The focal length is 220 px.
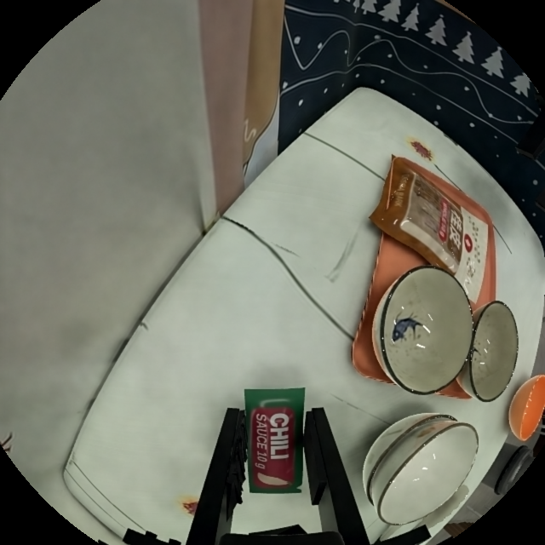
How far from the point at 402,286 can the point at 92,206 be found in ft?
0.827

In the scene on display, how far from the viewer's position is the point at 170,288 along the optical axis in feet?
0.721

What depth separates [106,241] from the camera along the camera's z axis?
117 mm

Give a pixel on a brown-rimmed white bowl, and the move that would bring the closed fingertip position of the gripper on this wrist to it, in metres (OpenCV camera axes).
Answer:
(444, 452), offset (0.180, 0.104, 0.024)

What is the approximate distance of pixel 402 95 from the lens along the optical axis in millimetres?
323

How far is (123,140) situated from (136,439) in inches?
11.45

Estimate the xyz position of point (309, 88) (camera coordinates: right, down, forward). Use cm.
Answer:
(5.2, -25.9, 23.5)

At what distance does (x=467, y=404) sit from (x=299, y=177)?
15.17 inches

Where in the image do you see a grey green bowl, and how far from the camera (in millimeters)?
(482, 379), 165 millimeters

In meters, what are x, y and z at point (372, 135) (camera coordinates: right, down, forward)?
(0.160, -0.219, 0.284)

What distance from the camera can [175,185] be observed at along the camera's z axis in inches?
5.73

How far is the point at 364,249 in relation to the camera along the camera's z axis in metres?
0.232

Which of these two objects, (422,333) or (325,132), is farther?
(325,132)

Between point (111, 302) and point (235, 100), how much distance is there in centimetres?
19.2

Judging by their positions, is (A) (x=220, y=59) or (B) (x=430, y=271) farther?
(B) (x=430, y=271)

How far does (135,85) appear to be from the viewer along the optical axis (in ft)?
0.208

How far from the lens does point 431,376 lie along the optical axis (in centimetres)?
15.8

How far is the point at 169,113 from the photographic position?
0.092 metres

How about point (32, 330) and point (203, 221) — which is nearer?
point (32, 330)
